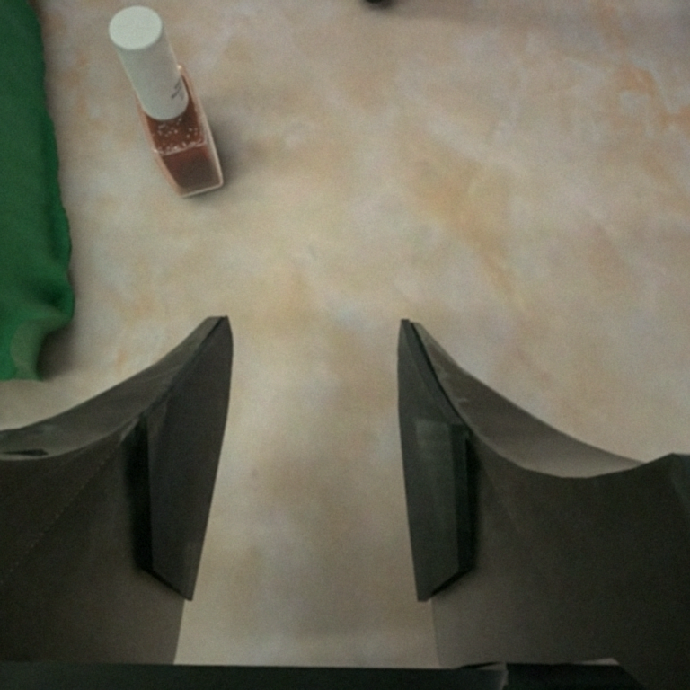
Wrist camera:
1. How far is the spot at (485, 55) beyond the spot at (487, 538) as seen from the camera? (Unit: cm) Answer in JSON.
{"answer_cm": 15.8}
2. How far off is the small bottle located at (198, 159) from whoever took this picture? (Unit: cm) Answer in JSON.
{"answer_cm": 19.9}
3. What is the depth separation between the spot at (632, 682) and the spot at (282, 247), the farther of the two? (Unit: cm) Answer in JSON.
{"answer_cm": 14.5}
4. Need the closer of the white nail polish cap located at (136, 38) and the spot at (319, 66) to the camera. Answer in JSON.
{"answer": "white nail polish cap located at (136, 38)"}
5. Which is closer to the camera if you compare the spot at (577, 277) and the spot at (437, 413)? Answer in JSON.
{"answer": "spot at (437, 413)"}
